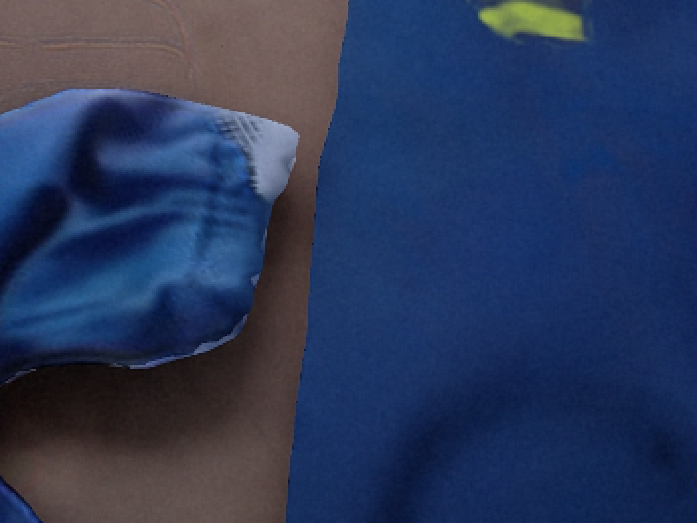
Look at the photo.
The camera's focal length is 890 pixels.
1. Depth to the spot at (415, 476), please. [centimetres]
Approximately 33.6 cm.
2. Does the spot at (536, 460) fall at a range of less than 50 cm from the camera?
Yes.
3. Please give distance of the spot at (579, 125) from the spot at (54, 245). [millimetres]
It's about 245 mm.
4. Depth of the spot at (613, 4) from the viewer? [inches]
Depth: 19.2 in.
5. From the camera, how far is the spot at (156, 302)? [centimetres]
The spot at (156, 302) sits about 35.7 cm away.
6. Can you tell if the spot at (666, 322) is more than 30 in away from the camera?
No.
